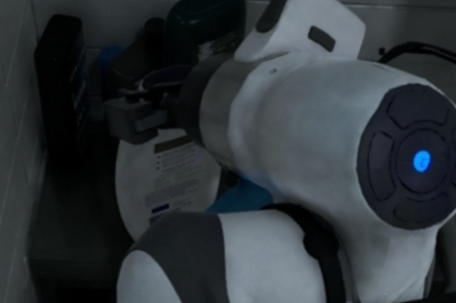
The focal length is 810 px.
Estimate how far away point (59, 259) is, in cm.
85.7
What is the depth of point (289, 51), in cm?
50.4
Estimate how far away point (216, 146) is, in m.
0.523
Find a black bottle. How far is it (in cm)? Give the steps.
Pixel: (68, 121)
Endpoints: (55, 14), (70, 158)
Span in the image = √((70 - 55)² + (158 - 14)²) = 145 px
Actual span ≈ 15.9 cm
Distance from the camera = focal length × actual span / span in the image = 810 × 15.9 / 145 = 88.8 cm
